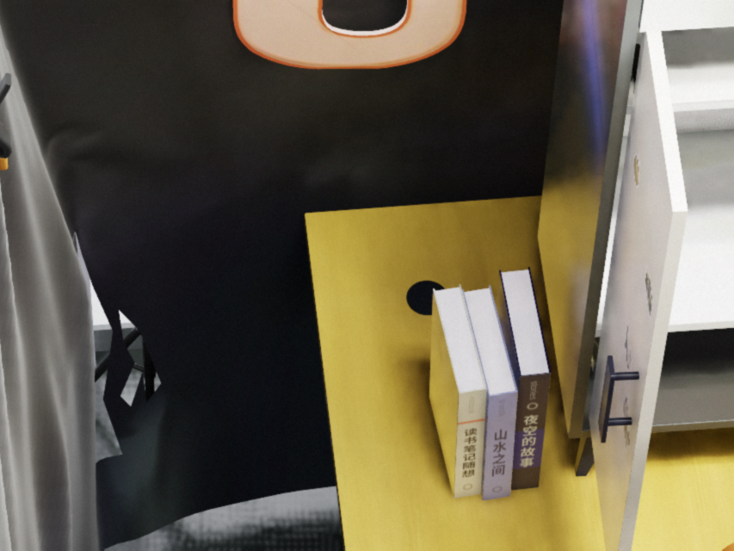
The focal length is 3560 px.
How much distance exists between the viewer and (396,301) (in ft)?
15.625

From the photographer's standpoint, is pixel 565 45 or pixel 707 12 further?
pixel 565 45

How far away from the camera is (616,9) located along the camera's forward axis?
3865 mm

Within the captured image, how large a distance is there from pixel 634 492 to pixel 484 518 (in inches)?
17.74

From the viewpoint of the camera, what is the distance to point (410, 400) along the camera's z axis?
4.673 metres

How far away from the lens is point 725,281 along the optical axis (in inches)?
172.68

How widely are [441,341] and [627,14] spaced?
0.772 metres

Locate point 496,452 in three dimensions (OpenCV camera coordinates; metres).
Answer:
(0.163, 0.223, 4.495)

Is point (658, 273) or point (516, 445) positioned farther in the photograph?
point (516, 445)

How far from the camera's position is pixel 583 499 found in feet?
15.071

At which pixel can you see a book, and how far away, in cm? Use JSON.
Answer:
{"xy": [468, 393], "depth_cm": 438.7}

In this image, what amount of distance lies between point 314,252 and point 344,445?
12.14 inches

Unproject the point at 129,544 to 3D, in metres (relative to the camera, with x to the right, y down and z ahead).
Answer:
(-0.361, 0.409, 5.410)

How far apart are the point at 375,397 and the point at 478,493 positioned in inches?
7.82

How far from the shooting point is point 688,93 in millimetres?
3983

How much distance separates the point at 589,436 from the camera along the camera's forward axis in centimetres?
450.9

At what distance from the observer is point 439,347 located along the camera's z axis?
14.751ft

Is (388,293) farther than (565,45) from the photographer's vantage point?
Yes
